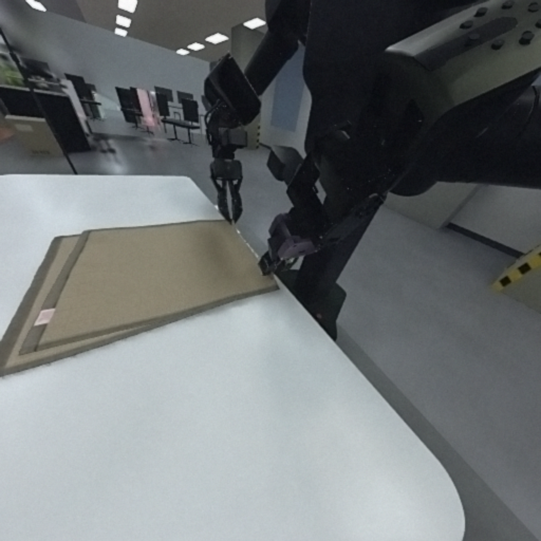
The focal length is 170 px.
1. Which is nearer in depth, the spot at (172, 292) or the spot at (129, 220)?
The spot at (172, 292).
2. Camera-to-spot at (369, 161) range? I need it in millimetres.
About 164 millimeters.
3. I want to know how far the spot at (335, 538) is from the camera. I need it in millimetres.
About 165 millimeters.
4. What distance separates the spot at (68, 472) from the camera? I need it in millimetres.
About 169 millimeters.
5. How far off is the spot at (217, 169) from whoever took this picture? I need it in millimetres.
About 471 millimeters.
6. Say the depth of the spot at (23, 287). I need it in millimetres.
About 301 millimeters.
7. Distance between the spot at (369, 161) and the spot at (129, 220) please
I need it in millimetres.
About 607 millimeters.
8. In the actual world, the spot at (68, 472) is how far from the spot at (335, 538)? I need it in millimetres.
About 263 millimeters.
